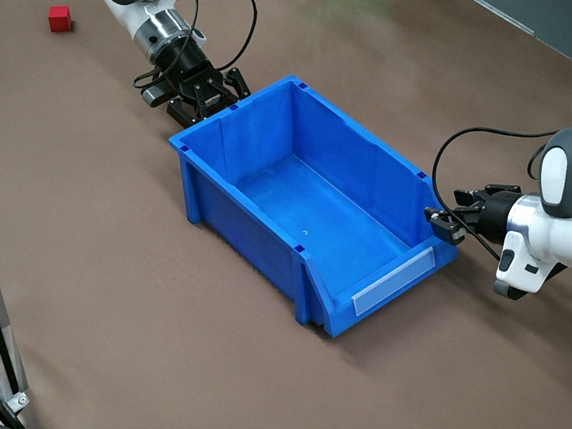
At what distance from the camera does the red cube at (x=61, y=22) appear (m)? Number only.
2.35
how far pixel (x=80, y=9) from the blue plastic bin at (x=314, y=202)
Report lengths in m. Number only.
0.72
Give me the depth of the blue plastic bin at (x=314, y=202). Report lengths in m. Number only.
1.99
what depth is pixel (x=119, y=126) at
Report lengths in m. Number only.
2.16
